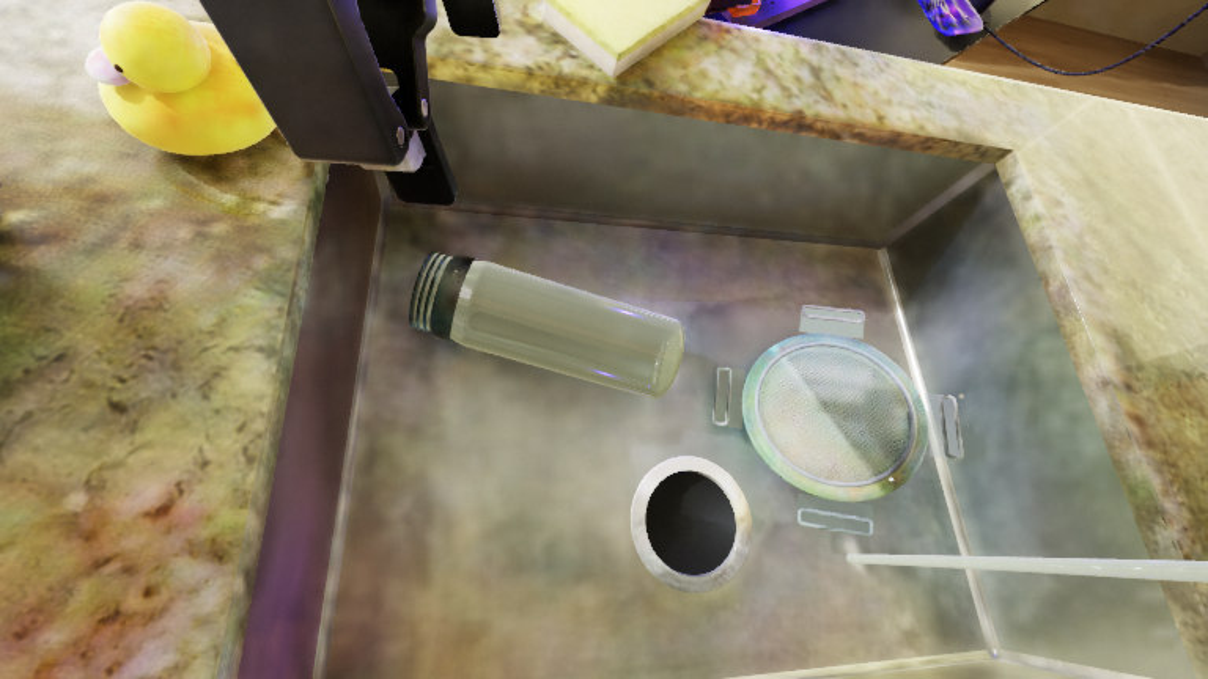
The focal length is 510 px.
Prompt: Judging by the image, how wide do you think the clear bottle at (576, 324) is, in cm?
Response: 6.6

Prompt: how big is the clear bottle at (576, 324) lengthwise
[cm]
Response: 20.3

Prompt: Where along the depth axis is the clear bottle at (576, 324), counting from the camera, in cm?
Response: 38.1

